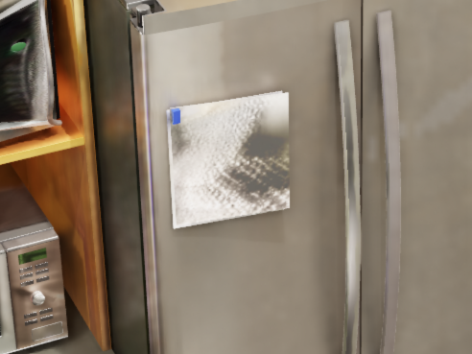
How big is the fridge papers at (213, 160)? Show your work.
True span ≈ 22.2 cm
Endpoints: (169, 163), (288, 156)
Apparent span = √((288 − 169)² + (163 − 156)²) = 119 px
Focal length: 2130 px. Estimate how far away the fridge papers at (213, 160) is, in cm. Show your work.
Distance from the camera = focal length × true span ÷ apparent span = 2130 × 22.2 ÷ 119 = 397.4 cm
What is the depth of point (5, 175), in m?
4.526
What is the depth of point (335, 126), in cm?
394.7
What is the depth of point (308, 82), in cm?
387.9
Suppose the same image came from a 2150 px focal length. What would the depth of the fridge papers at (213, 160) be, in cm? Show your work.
Distance from the camera = focal length × true span ÷ apparent span = 2150 × 22.2 ÷ 119 = 401.1 cm
